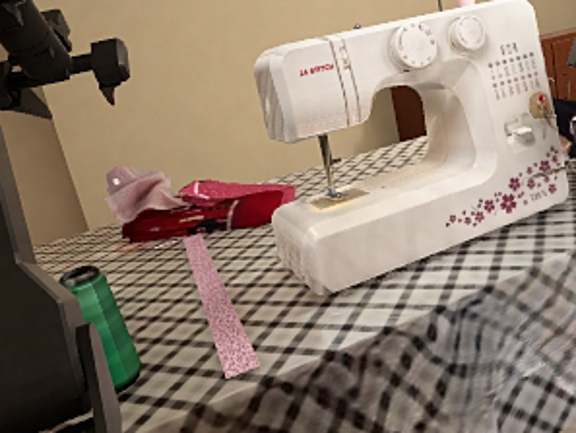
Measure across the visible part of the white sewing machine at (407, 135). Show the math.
True size: about 27.0 cm
Endpoints: (365, 27), (450, 246)
Size in the image = sqrt((450 - 365)^2 + (246 - 27)^2) = 235 px
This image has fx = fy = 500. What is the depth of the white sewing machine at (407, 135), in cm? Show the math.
Distance = focal length * true size / size in the image = 500 * 27.0 / 235 = 57.4 cm
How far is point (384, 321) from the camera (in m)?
0.48
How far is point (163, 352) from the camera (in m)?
0.51
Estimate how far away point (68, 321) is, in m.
0.26
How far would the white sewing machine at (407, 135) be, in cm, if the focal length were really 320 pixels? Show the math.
Distance = focal length * true size / size in the image = 320 * 27.0 / 235 = 36.8 cm
